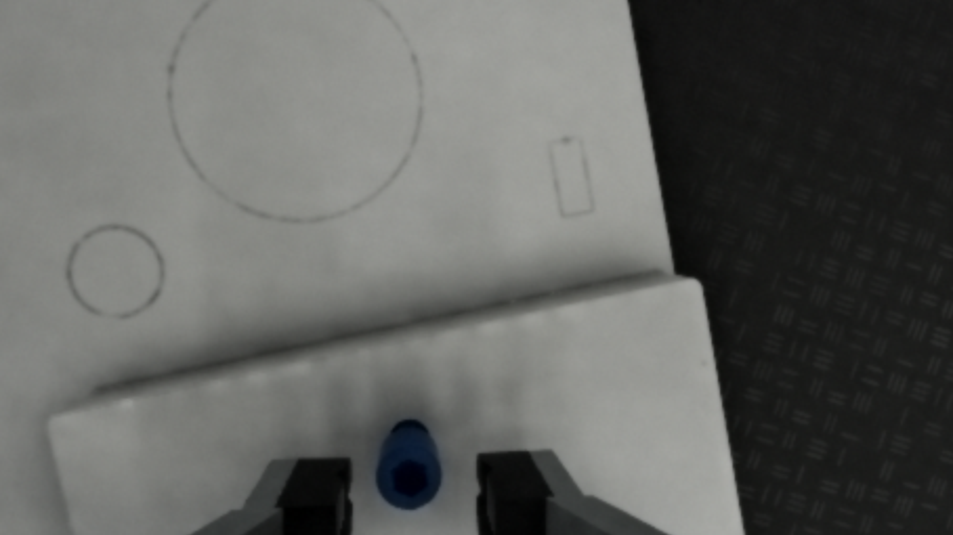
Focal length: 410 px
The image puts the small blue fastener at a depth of 7.9 cm.
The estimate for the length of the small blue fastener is 1.8 cm.
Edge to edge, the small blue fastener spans 1.2 cm.
